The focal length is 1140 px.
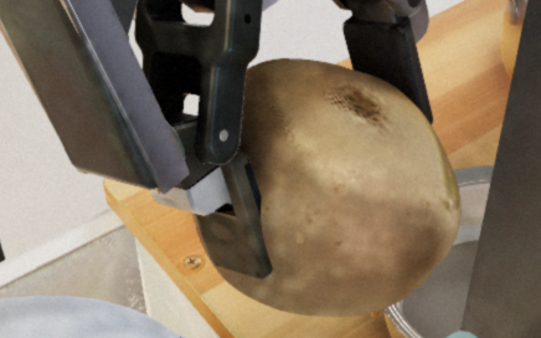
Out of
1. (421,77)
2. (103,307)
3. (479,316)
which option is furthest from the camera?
(421,77)

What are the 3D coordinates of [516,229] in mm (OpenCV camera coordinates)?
(52, 13, 240)

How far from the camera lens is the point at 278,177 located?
29.0cm

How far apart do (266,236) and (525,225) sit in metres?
0.080

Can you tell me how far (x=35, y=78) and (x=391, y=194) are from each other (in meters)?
0.096

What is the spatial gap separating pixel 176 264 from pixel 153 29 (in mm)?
179

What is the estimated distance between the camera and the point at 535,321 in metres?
0.249

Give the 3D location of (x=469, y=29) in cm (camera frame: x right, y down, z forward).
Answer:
(9.7, -6.8, 54.6)

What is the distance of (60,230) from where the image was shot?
4.045 ft

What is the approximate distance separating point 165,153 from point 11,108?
3.771ft

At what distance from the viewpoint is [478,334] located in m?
0.274

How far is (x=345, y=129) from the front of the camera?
0.300 m

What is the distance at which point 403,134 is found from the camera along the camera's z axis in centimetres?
31.3

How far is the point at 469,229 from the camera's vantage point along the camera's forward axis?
45.2 cm

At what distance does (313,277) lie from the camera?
11.81 inches

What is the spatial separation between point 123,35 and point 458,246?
23.6cm

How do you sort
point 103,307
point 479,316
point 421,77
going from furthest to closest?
point 421,77, point 479,316, point 103,307

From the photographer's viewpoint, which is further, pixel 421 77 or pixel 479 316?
pixel 421 77

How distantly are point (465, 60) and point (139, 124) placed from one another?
30.4cm

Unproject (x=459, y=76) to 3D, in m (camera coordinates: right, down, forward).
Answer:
(0.088, -0.043, 0.521)

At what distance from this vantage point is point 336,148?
0.294 meters
